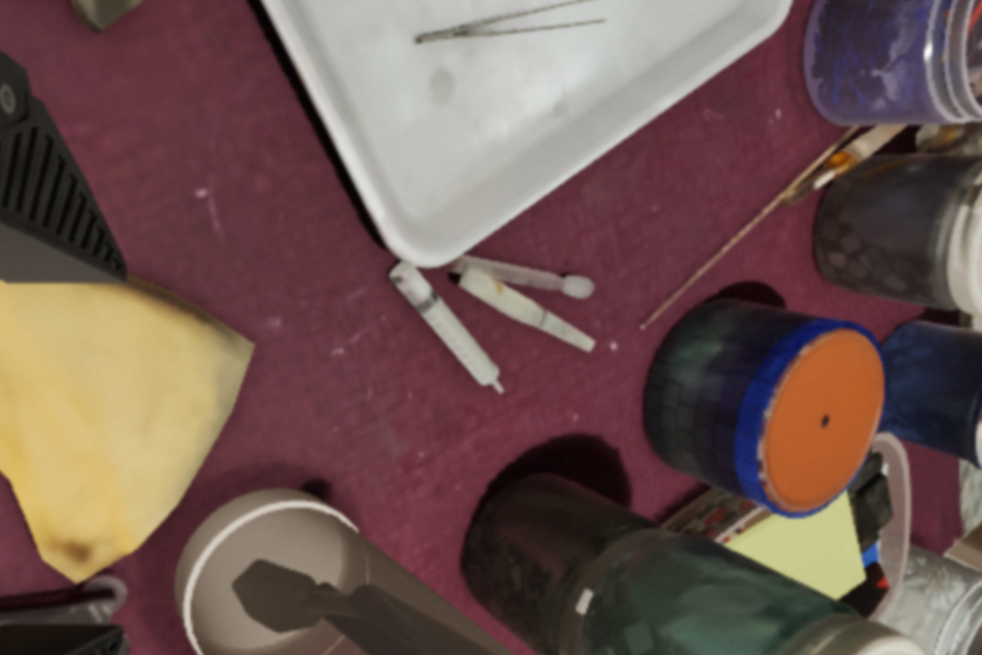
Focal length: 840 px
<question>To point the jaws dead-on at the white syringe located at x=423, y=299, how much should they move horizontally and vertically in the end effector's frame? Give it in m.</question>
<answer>0.066 metres to the right, 0.078 metres up</answer>
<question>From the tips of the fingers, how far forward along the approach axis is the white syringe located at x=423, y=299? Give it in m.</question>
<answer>~0.237 metres</answer>
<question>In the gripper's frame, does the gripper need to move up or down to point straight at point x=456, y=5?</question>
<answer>up</answer>
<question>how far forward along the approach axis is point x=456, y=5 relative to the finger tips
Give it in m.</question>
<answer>~0.208 metres</answer>
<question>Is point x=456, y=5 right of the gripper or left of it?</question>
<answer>right</answer>
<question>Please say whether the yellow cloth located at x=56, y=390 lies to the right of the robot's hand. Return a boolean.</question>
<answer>false</answer>
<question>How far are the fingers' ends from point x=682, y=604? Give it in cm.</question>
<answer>~26.7 centimetres</answer>
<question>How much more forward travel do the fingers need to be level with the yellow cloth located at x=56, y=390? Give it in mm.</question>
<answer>~148 millimetres</answer>
